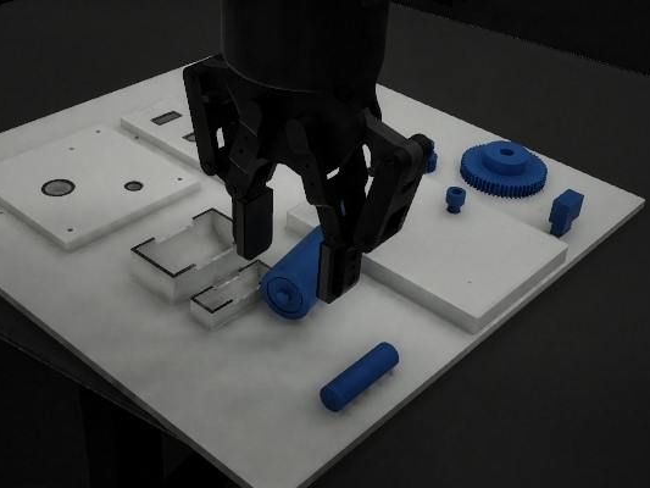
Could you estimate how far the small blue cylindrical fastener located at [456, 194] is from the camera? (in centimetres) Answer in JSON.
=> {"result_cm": 61.0}
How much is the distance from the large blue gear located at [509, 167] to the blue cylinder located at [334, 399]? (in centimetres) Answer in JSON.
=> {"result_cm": 26.4}
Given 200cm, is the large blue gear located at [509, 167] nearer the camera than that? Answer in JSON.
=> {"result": true}
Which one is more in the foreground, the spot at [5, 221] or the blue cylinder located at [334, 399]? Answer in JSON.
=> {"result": "blue cylinder located at [334, 399]"}
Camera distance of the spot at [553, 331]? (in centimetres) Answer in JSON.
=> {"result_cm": 55.8}
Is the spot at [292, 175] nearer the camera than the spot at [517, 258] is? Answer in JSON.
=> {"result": false}
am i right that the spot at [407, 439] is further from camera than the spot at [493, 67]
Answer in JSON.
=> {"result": false}
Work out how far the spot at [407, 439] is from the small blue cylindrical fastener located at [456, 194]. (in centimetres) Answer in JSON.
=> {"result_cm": 19.1}
